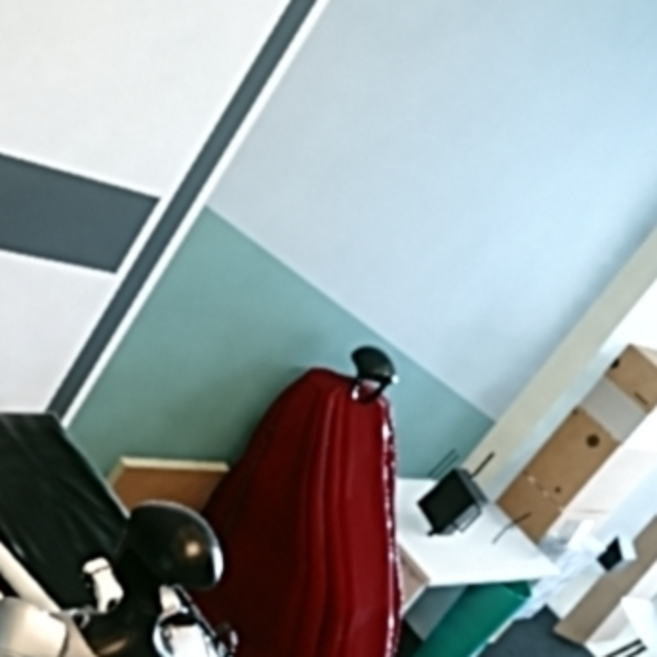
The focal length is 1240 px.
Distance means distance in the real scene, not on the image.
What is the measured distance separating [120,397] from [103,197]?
2.061 ft

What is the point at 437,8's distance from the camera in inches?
111.81

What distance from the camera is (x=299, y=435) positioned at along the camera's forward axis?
10.835 feet

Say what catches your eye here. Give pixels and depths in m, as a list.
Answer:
- white table leg (21,587): 2.143 m

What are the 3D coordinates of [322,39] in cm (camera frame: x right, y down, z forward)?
(-1.8, -59.4, 267.4)

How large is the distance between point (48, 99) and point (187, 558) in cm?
111.9

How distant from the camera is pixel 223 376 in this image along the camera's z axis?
3.220 metres

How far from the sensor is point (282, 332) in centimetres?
325.9

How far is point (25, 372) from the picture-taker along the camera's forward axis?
2.738m

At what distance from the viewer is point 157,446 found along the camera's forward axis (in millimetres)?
3236

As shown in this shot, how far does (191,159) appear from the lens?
265.0 centimetres

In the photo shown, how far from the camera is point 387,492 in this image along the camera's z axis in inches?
137.48

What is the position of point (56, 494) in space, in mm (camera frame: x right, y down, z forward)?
(-564, 342, 2518)
